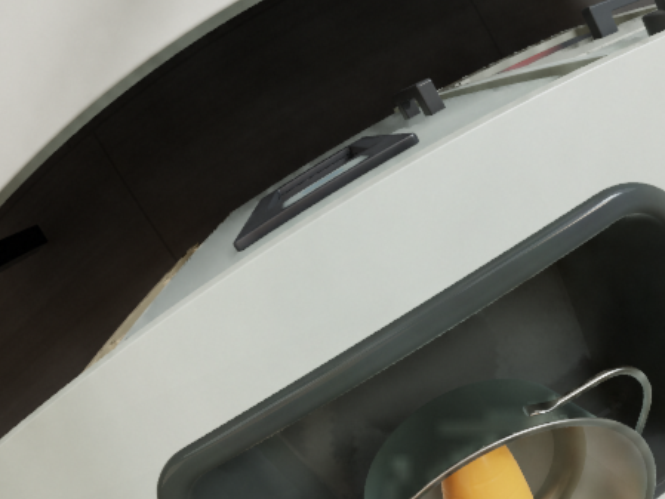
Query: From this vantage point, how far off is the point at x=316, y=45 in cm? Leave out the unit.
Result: 63.3
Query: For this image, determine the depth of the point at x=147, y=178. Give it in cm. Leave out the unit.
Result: 66.0
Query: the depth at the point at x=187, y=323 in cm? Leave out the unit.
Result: 13.8
